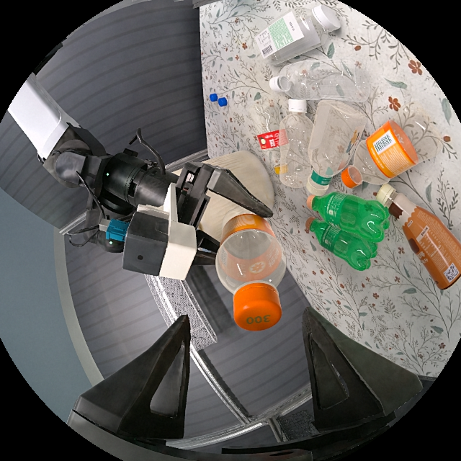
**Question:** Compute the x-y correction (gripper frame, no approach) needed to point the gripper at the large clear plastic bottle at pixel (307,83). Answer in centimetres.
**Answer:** 8.7 to the right / 19.6 up

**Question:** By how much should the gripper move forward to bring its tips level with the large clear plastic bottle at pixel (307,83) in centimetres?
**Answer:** 15.5

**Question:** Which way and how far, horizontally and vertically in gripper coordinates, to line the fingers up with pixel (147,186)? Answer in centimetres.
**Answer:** 10.0 to the left / 6.0 up

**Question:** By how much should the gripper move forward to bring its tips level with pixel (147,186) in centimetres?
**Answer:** 10.8

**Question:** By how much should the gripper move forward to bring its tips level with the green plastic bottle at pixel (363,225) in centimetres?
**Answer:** 11.9

